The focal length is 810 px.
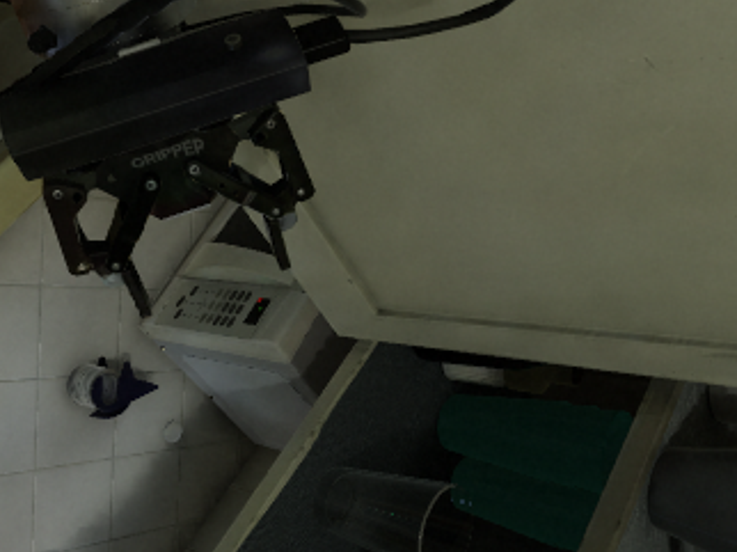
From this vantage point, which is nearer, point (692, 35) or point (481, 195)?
point (692, 35)

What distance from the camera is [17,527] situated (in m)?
0.91

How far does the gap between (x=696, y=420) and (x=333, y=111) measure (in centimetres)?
40.0

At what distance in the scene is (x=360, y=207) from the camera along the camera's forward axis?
64.3 cm

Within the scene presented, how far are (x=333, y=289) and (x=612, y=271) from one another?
0.27 m

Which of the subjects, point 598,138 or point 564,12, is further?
point 598,138

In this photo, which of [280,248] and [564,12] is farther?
[280,248]

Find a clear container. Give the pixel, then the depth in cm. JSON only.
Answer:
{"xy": [401, 516], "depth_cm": 69.1}

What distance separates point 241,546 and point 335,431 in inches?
5.85

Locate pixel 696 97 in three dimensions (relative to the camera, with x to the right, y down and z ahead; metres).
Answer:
(0.167, -0.090, 0.433)

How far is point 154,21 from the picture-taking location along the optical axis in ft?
1.26

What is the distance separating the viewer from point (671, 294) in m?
0.56

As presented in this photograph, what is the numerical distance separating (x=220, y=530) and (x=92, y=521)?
0.635 ft

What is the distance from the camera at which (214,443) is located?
3.766 feet

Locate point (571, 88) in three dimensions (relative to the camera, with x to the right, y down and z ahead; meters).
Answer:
(0.111, -0.103, 0.464)

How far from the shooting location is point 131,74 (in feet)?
1.15

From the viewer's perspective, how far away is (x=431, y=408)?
3.027ft

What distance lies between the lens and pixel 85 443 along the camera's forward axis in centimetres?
98.1
